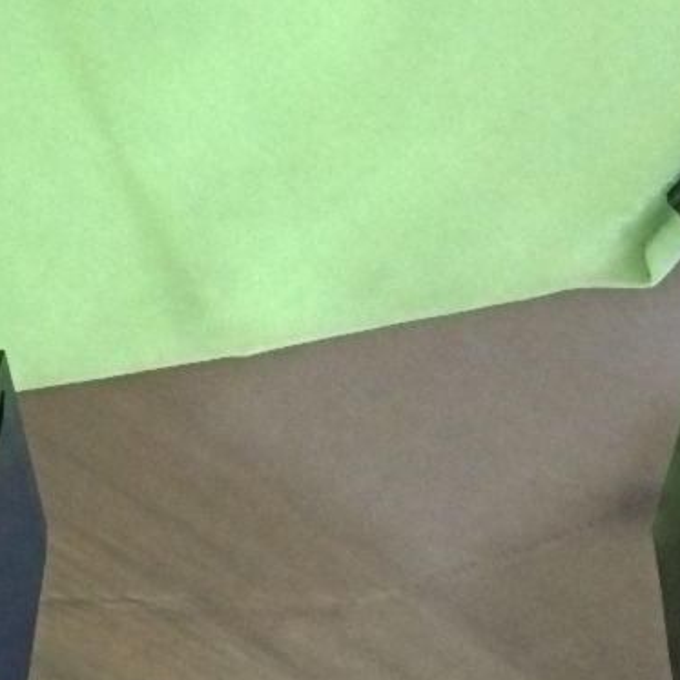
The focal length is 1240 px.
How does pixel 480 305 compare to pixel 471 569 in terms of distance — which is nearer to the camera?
pixel 480 305

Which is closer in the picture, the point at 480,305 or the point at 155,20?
the point at 155,20

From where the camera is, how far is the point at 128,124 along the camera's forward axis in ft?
0.661

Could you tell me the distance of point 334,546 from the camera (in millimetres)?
280

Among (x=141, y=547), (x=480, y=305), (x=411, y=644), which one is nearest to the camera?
(x=480, y=305)

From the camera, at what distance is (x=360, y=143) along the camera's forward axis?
0.208m

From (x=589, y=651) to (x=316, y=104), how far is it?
0.565ft

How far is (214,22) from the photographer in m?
0.191

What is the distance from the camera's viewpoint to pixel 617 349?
24.4 centimetres

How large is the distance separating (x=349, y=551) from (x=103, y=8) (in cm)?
14.2

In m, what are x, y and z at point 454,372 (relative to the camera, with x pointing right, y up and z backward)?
(0.023, -0.006, -0.247)

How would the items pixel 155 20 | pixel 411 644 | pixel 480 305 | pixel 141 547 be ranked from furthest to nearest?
pixel 411 644 → pixel 141 547 → pixel 480 305 → pixel 155 20

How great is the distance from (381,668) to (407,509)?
0.193 feet

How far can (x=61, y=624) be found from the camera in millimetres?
295

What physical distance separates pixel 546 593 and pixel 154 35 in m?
0.168

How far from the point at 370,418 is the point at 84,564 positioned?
7.7cm

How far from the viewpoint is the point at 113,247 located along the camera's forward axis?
0.220m

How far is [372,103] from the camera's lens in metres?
0.202

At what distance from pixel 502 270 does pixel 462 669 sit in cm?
12.9

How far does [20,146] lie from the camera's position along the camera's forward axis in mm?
205

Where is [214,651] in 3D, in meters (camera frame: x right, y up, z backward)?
(-0.030, -0.075, -0.305)

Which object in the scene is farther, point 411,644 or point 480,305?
point 411,644

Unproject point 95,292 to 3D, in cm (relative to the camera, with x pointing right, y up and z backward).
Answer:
(-4.5, 0.9, -22.7)
